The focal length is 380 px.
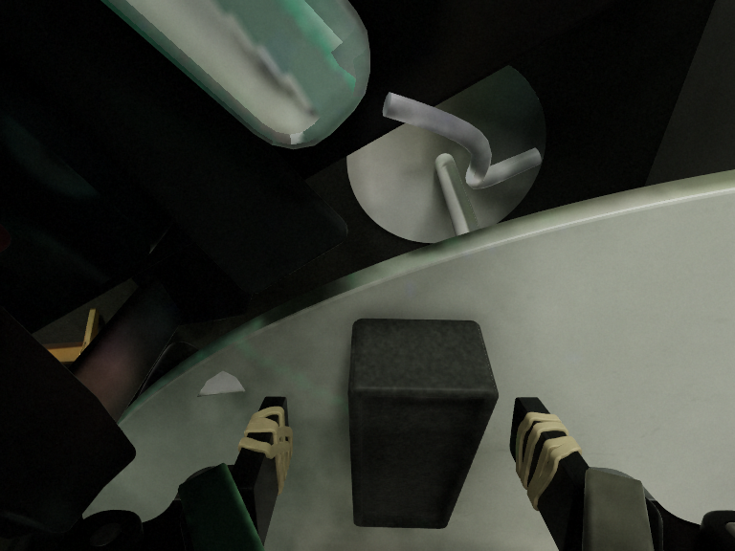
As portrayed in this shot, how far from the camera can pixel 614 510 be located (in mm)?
73

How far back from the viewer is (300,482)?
0.242m

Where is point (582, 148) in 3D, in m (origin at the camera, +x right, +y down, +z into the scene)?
(0.666, -0.393, 1.191)

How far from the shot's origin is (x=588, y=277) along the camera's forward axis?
0.131m

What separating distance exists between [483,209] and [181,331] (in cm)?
141.3

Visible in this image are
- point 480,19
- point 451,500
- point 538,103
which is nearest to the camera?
point 480,19

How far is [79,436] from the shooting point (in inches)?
3.61

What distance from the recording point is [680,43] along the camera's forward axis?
1008mm

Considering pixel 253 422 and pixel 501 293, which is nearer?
pixel 253 422

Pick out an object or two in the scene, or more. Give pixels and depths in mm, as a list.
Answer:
- dark grey rectangular block [422,401]: 127 mm

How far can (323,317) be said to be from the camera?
0.146 m

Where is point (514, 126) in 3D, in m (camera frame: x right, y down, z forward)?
(0.437, -0.442, 1.142)

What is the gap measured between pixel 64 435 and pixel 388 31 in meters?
0.110

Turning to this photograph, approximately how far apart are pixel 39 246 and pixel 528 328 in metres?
0.150

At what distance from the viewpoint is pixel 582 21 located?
65mm

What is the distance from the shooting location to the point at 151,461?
0.228 meters

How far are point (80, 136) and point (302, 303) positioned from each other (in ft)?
0.286

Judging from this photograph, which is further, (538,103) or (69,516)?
(538,103)
